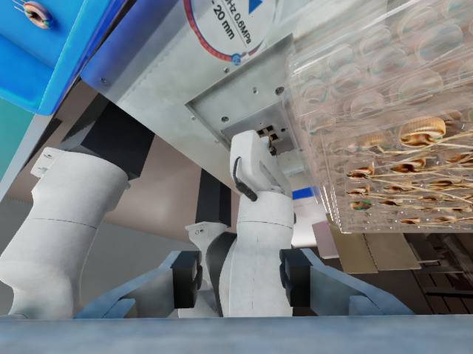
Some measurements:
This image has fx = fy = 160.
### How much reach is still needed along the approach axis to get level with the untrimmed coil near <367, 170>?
55 millimeters.

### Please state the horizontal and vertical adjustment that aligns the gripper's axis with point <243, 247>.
5 millimeters to the right and 58 millimeters down.

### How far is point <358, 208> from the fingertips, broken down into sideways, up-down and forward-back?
140 millimeters to the right, 2 millimeters up and 106 millimeters forward.

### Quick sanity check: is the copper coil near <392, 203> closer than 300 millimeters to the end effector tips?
Yes.

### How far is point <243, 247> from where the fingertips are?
141 millimeters.

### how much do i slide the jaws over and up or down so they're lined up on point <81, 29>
144 millimeters to the left and 176 millimeters up.

